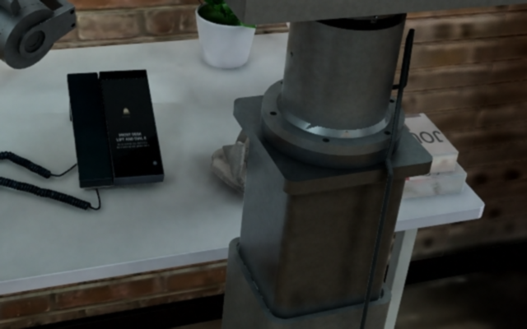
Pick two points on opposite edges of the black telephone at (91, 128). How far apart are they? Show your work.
Real size ≈ 4.6 cm
Edges: (73, 131), (105, 127)
Size in pixels = sqrt((105 - 73)^2 + (131 - 127)^2) = 32 px
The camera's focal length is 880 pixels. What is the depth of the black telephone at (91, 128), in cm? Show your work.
Depth = focal length * real size / size in pixels = 880 * 4.6 / 32 = 126.5 cm
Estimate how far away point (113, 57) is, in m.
1.590
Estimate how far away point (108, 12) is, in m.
1.602
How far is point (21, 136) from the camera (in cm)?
135.1
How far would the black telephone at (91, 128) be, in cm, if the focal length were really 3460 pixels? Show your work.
Depth = focal length * real size / size in pixels = 3460 * 4.6 / 32 = 497.4 cm
